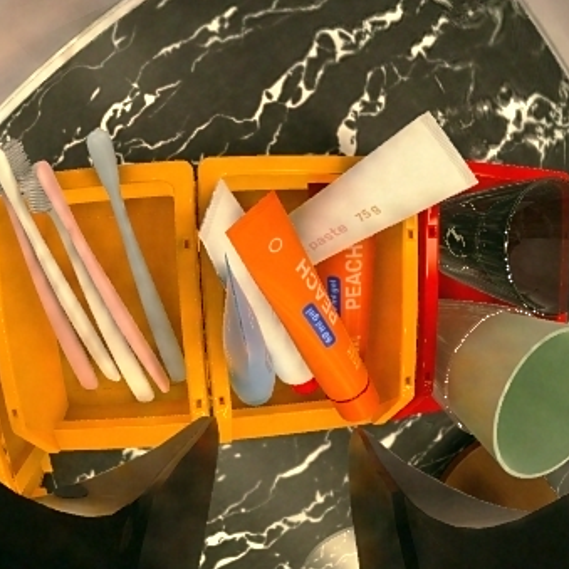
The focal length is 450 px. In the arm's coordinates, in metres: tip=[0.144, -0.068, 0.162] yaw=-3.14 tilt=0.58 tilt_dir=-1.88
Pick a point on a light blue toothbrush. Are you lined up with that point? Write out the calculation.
Light blue toothbrush: at (167, 339)
Spot straight below the gripper: (259, 352)
Error right in the image ≈ -0.050 m
Error up in the image ≈ -0.012 m (measured parallel to the ground, though from here the point appears above the landing spot)
Image right, in the arm's axes = (cos(yaw), sin(yaw)) = (cos(-3.14), sin(-3.14)) = (-1.000, -0.002)
Image up, in the arm's axes = (-sin(yaw), cos(yaw)) = (0.002, -1.000)
Move = error right × image right + error up × image up = -0.050 × (-1.000, -0.002) + (-0.012) × (0.002, -1.000) = (0.050, 0.012) m
New position = tip + move = (0.144, -0.068) + (0.050, 0.012) = (0.194, -0.056) m
Length of the move = √(0.050² + 0.012²) = 0.051 m
Lined up (within 0.02 m)? 0.051 ≥ 0.02, so no
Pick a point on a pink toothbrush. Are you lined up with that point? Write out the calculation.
Pink toothbrush: at (32, 183)
Spot straight below the gripper: (259, 352)
Error right in the image ≈ -0.105 m
Error up in the image ≈ 0.080 m
Image right, in the arm's axes = (cos(yaw), sin(yaw)) = (cos(-3.14), sin(-3.14)) = (-1.000, -0.002)
Image up, in the arm's axes = (-sin(yaw), cos(yaw)) = (0.002, -1.000)
Move = error right × image right + error up × image up = -0.105 × (-1.000, -0.002) + 0.080 × (0.002, -1.000) = (0.105, -0.080) m
New position = tip + move = (0.144, -0.068) + (0.105, -0.080) = (0.249, -0.148) m
Length of the move = √(0.105² + (-0.080)²) = 0.132 m
Lined up (within 0.02 m)? 0.132 ≥ 0.02, so no
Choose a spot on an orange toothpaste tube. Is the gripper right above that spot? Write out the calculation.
Orange toothpaste tube: at (304, 294)
Spot straight below the gripper: (259, 352)
Error right in the image ≈ 0.027 m
Error up in the image ≈ 0.023 m
Image right, in the arm's axes = (cos(yaw), sin(yaw)) = (cos(-3.14), sin(-3.14)) = (-1.000, -0.002)
Image up, in the arm's axes = (-sin(yaw), cos(yaw)) = (0.002, -1.000)
Move = error right × image right + error up × image up = 0.027 × (-1.000, -0.002) + 0.023 × (0.002, -1.000) = (-0.027, -0.023) m
New position = tip + move = (0.144, -0.068) + (-0.027, -0.023) = (0.117, -0.091) m
Length of the move = √((-0.027)² + (-0.023)²) = 0.035 m
Lined up (within 0.02 m)? 0.035 ≥ 0.02, so no
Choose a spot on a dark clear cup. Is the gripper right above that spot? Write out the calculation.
Dark clear cup: at (558, 249)
Spot straight below the gripper: (259, 352)
Error right in the image ≈ 0.198 m
Error up in the image ≈ 0.055 m
Image right, in the arm's axes = (cos(yaw), sin(yaw)) = (cos(-3.14), sin(-3.14)) = (-1.000, -0.002)
Image up, in the arm's axes = (-sin(yaw), cos(yaw)) = (0.002, -1.000)
Move = error right × image right + error up × image up = 0.198 × (-1.000, -0.002) + 0.055 × (0.002, -1.000) = (-0.198, -0.055) m
New position = tip + move = (0.144, -0.068) + (-0.198, -0.055) = (-0.054, -0.123) m
Length of the move = √((-0.198)² + (-0.055)²) = 0.205 m
Lined up (within 0.02 m)? 0.205 ≥ 0.02, so no
